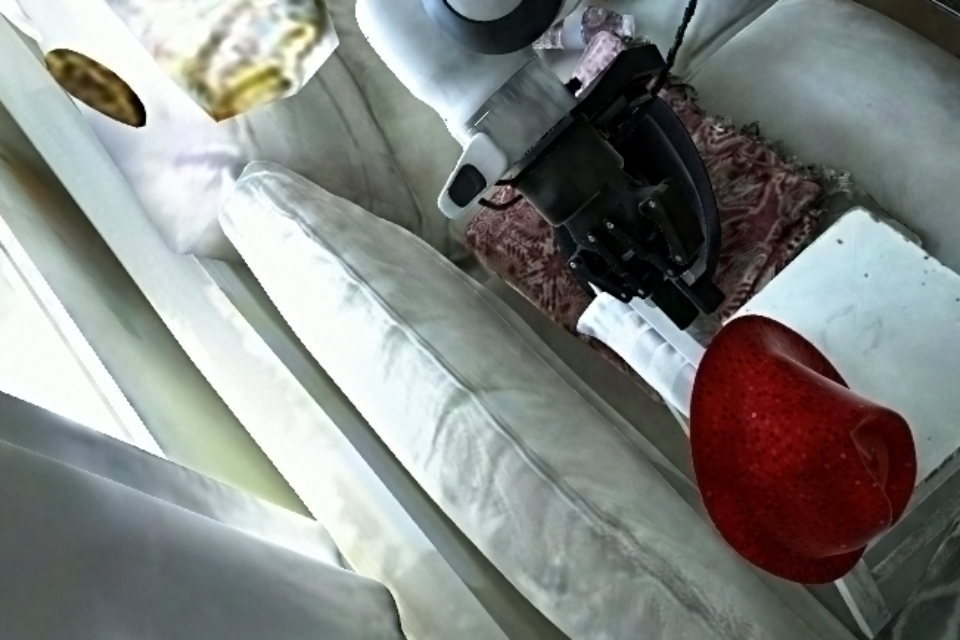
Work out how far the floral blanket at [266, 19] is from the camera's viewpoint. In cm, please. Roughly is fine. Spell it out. One hundred fifty centimetres
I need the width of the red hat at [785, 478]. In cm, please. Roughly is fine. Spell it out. Nineteen centimetres
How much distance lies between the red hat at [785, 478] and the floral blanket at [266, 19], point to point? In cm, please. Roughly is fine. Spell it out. Ninety-two centimetres
